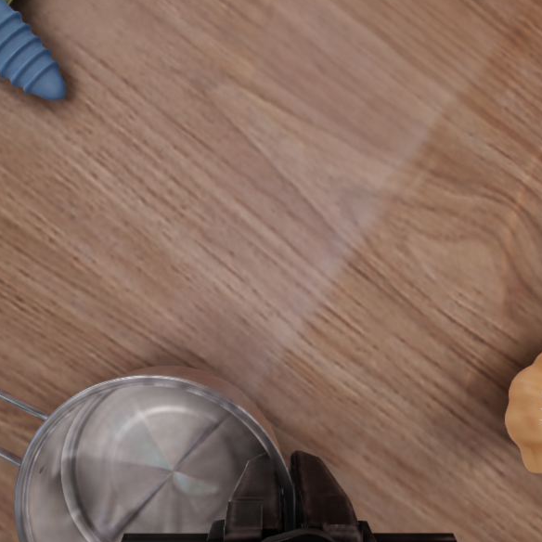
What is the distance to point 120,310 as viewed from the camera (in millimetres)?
214

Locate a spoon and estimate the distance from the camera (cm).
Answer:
(14, 42), 18.6 cm

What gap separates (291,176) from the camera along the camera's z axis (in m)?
0.21

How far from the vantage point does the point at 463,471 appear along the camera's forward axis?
0.22 m

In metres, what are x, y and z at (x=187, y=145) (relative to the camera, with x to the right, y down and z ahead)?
(-0.036, -0.054, 0.207)

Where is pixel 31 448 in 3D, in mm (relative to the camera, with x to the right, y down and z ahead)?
(-83, 61, 166)

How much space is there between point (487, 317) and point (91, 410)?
173 mm

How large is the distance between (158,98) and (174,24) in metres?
0.03

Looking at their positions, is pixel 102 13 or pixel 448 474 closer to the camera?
pixel 102 13

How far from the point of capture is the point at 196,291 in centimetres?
21.3

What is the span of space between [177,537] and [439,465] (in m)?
0.13

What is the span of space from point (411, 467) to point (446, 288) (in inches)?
3.27

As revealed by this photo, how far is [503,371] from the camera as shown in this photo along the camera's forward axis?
21.8 centimetres

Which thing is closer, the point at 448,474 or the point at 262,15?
the point at 262,15

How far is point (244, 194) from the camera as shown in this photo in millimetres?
209

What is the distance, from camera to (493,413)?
220 mm

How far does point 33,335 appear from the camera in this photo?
0.705 ft
